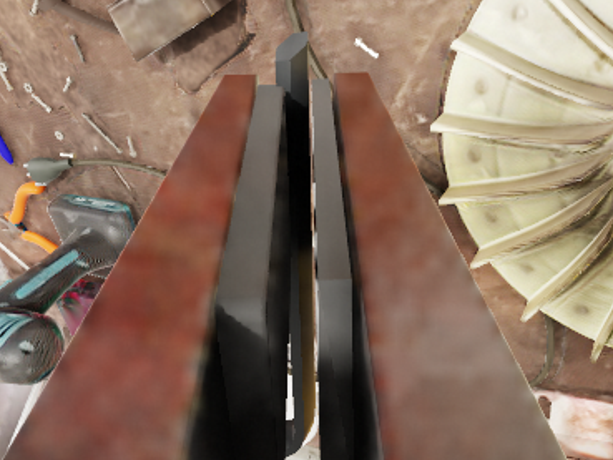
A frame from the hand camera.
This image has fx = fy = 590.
The photo places the orange handled cutters seen at column 14, row 218 at a depth of 57.1 cm.
In this image, the depth of the spot at pixel column 85, row 140 is roughly 48.0 cm.
The scene depth at the spot at pixel column 185, row 50 is 39.3 cm.
The actual distance between the spot at pixel column 294, row 62 and the orange handled cutters seen at column 14, row 218 is close to 57.8 cm.
When the spot at pixel column 123, row 234 and the spot at pixel column 294, row 62 are compared by camera distance, the farther is the spot at pixel column 123, row 234.
The estimated distance from the spot at pixel column 364, row 205 to the spot at pixel column 567, row 208 is 31.1 cm.
The spot at pixel column 215, row 148 lies at roughly 5.1 cm from the camera.
